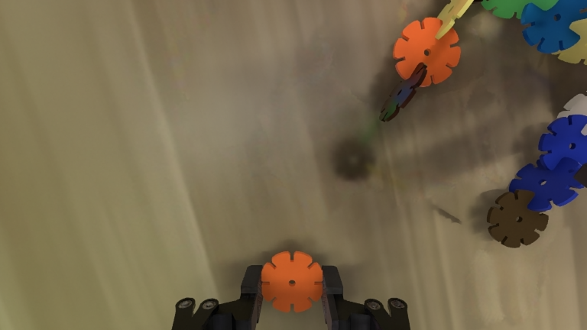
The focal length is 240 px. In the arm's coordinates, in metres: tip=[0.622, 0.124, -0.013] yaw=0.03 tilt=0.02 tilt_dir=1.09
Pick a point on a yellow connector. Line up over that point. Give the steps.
Yellow connector: at (447, 14)
Spot straight below the gripper: (291, 258)
Offset right in the picture ≈ 0.077 m
Offset up in the picture ≈ 0.135 m
Picture right, in the arm's axes = (cos(yaw), sin(yaw)) = (cos(0.03), sin(0.03)) = (1.000, 0.030)
Picture up, in the arm's axes = (-sin(yaw), cos(yaw)) = (-0.030, 1.000)
Move = offset right · picture right + offset up · picture up = 0.077 · (1.000, 0.030) + 0.135 · (-0.030, 1.000) = (0.073, 0.137) m
New position = tip + move = (0.622, 0.124) + (0.073, 0.137) = (0.695, 0.261) m
Length of the move = √(0.073² + 0.137²) = 0.155 m
Lined up before moving (within 0.02 m)? 0.155 ≥ 0.02, so no
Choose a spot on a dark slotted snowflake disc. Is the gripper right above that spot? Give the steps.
Dark slotted snowflake disc: at (391, 109)
Spot straight below the gripper: (291, 258)
Offset right in the picture ≈ 0.050 m
Offset up in the picture ≈ 0.089 m
Picture right, in the arm's axes = (cos(yaw), sin(yaw)) = (cos(0.03), sin(0.03)) = (1.000, 0.030)
Picture up, in the arm's axes = (-sin(yaw), cos(yaw)) = (-0.030, 1.000)
Move = offset right · picture right + offset up · picture up = 0.050 · (1.000, 0.030) + 0.089 · (-0.030, 1.000) = (0.047, 0.090) m
New position = tip + move = (0.622, 0.124) + (0.047, 0.090) = (0.669, 0.214) m
Length of the move = √(0.047² + 0.090²) = 0.102 m
Lined up (within 0.02 m)? 0.102 ≥ 0.02, so no
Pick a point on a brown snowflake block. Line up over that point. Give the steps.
Brown snowflake block: at (503, 232)
Spot straight below the gripper: (291, 258)
Offset right in the picture ≈ 0.115 m
Offset up in the picture ≈ 0.023 m
Picture right, in the arm's axes = (cos(yaw), sin(yaw)) = (cos(0.03), sin(0.03)) = (1.000, 0.030)
Picture up, in the arm's axes = (-sin(yaw), cos(yaw)) = (-0.030, 1.000)
Move = offset right · picture right + offset up · picture up = 0.115 · (1.000, 0.030) + 0.023 · (-0.030, 1.000) = (0.114, 0.026) m
New position = tip + move = (0.622, 0.124) + (0.114, 0.026) = (0.736, 0.150) m
Length of the move = √(0.114² + 0.026²) = 0.117 m
Lined up before moving (within 0.02 m)? 0.117 ≥ 0.02, so no
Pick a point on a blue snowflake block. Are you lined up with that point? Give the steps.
Blue snowflake block: at (565, 15)
Spot straight below the gripper: (291, 258)
Offset right in the picture ≈ 0.135 m
Offset up in the picture ≈ 0.134 m
Picture right, in the arm's axes = (cos(yaw), sin(yaw)) = (cos(0.03), sin(0.03)) = (1.000, 0.030)
Picture up, in the arm's axes = (-sin(yaw), cos(yaw)) = (-0.030, 1.000)
Move = offset right · picture right + offset up · picture up = 0.135 · (1.000, 0.030) + 0.134 · (-0.030, 1.000) = (0.131, 0.138) m
New position = tip + move = (0.622, 0.124) + (0.131, 0.138) = (0.753, 0.262) m
Length of the move = √(0.131² + 0.138²) = 0.190 m
Lined up (within 0.02 m)? 0.190 ≥ 0.02, so no
